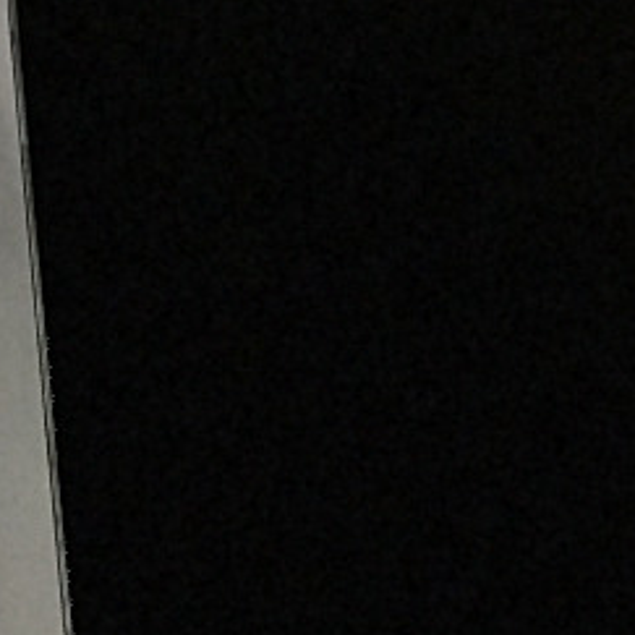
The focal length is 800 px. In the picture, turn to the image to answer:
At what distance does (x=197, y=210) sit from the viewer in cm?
8.3

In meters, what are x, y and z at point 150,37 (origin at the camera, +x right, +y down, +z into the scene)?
(-0.017, -0.028, 0.080)

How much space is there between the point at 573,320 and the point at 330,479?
3.1cm

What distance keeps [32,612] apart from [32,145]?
411mm

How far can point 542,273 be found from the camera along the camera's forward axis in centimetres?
8.2

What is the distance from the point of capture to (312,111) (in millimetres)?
80

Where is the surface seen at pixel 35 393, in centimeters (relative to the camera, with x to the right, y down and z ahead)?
(-14.1, 3.7, 41.4)

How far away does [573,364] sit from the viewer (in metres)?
0.083

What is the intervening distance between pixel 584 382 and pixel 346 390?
2.5cm

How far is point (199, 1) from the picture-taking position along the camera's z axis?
3.11 inches

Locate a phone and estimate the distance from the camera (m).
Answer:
[260,469], 0.087 m

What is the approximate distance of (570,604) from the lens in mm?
88

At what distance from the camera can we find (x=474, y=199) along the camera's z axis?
0.081 meters

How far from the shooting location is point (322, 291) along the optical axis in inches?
3.28
